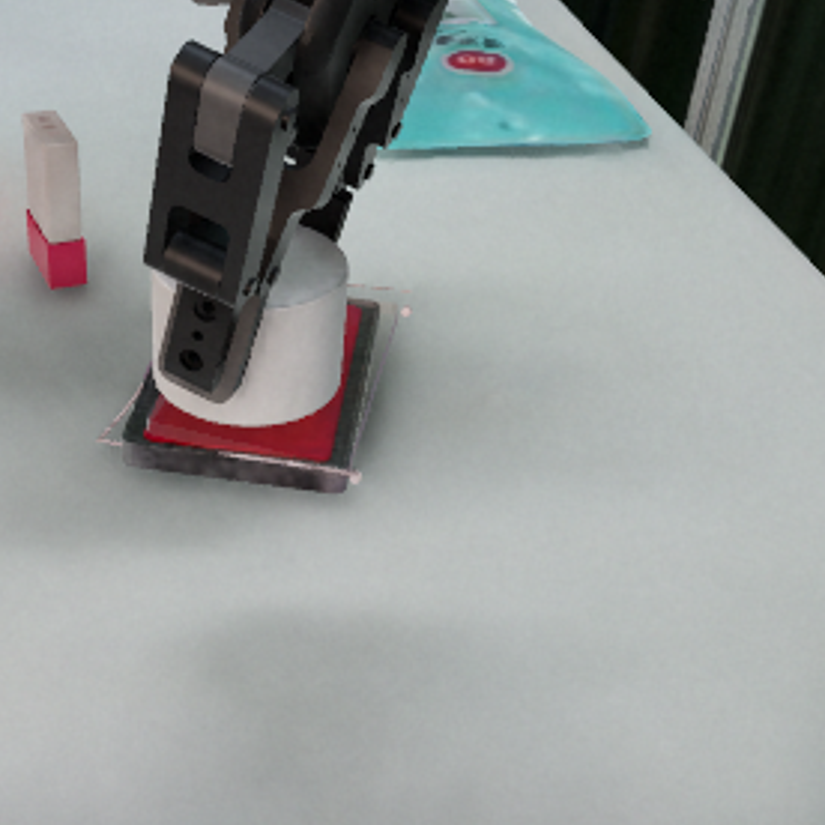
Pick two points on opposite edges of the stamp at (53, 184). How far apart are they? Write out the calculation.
Real size ≈ 7.2 cm
Edges: (50, 111), (59, 286)
Size in the image = sqrt((59 - 50)^2 + (286 - 111)^2) = 175 px
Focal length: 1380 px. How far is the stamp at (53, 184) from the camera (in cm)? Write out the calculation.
Distance = focal length * real size / size in the image = 1380 * 7.2 / 175 = 56.8 cm
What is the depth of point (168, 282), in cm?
36.3
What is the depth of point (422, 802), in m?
0.39
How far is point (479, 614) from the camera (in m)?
0.45
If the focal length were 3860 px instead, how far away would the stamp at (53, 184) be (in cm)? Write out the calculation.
Distance = focal length * real size / size in the image = 3860 * 7.2 / 175 = 158.8 cm
